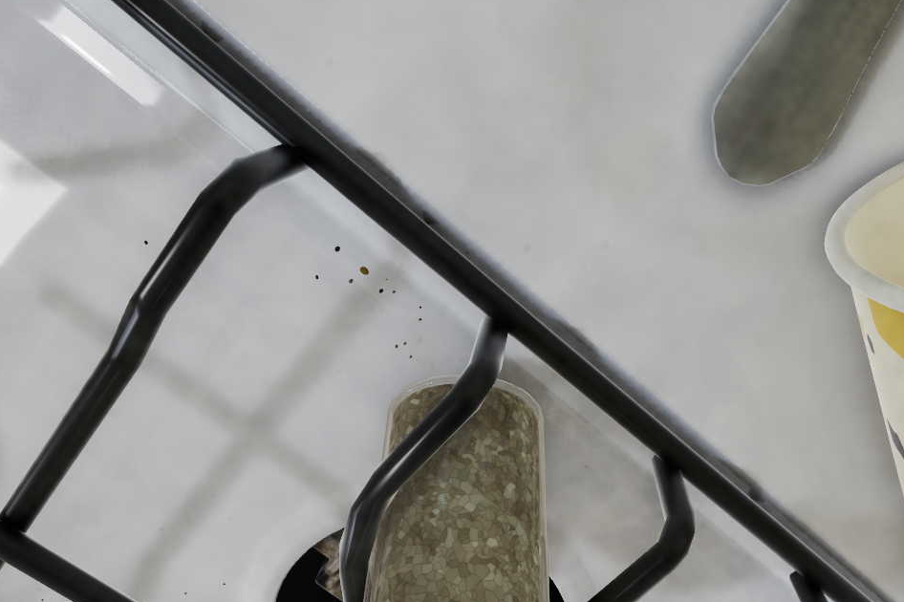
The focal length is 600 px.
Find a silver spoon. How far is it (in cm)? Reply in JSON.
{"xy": [807, 68], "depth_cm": 11.5}
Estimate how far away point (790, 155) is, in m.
0.12
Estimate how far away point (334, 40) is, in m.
0.12
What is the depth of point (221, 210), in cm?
10.6
